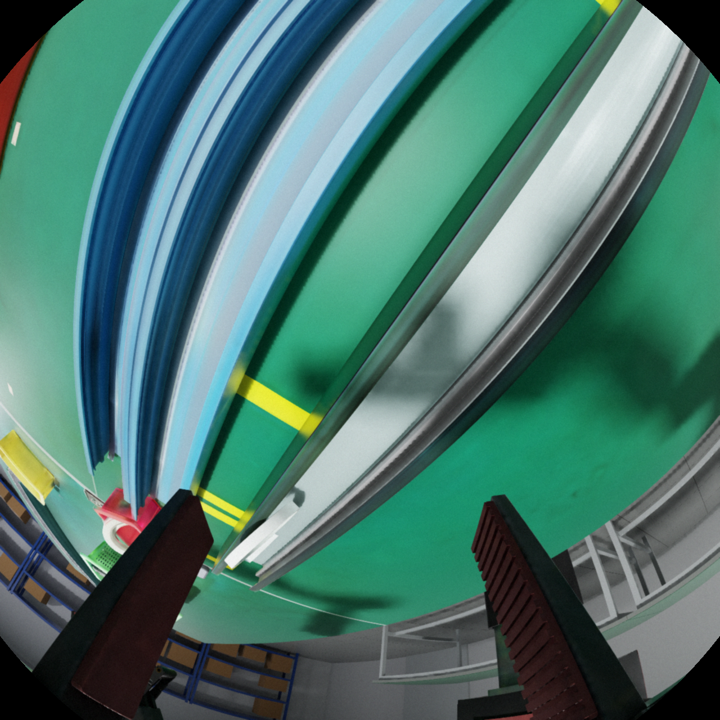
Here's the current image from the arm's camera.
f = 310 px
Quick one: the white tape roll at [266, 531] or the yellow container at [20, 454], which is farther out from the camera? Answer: the yellow container
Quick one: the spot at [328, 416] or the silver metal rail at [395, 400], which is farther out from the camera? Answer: the silver metal rail at [395, 400]
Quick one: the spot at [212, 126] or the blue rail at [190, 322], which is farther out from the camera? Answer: the blue rail at [190, 322]
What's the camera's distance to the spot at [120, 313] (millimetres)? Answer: ~187 millimetres
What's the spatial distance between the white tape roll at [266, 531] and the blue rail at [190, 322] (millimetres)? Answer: ~159 millimetres
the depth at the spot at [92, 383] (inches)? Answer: ~7.7 inches
